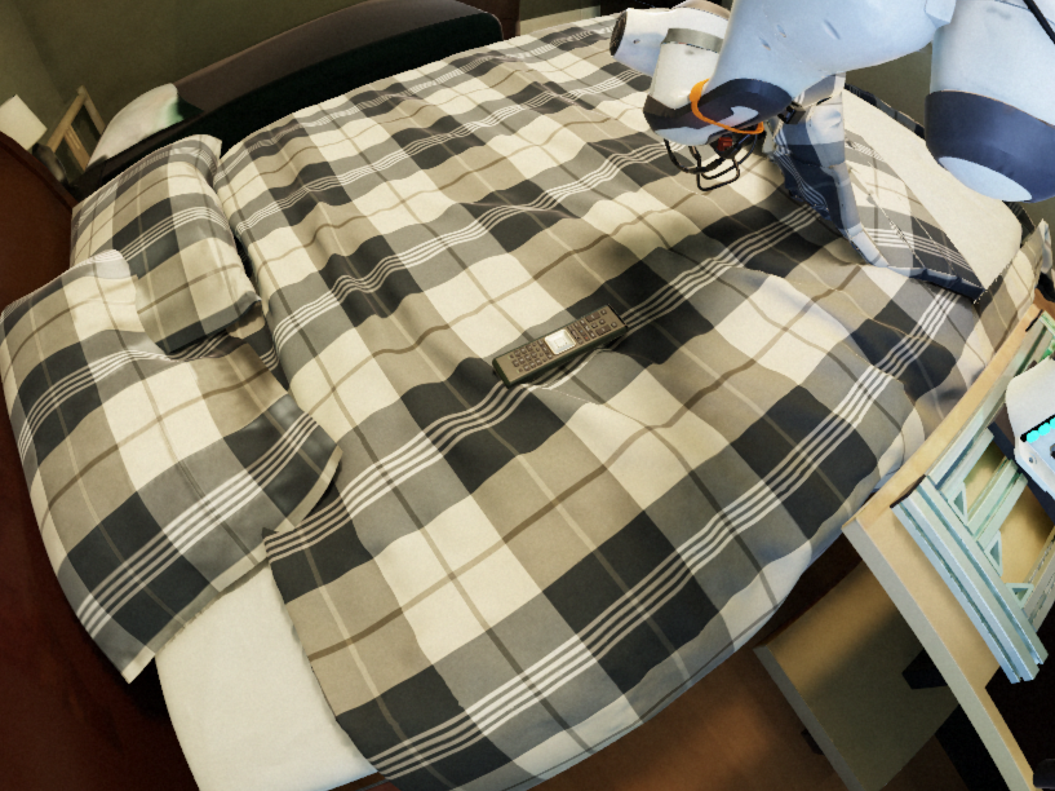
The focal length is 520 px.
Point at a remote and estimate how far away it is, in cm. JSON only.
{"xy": [552, 345], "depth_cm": 68.2}
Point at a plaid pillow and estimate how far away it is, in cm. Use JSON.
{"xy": [193, 250], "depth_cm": 77.7}
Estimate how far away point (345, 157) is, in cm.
100.4
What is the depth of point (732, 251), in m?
0.786
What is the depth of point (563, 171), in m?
0.963
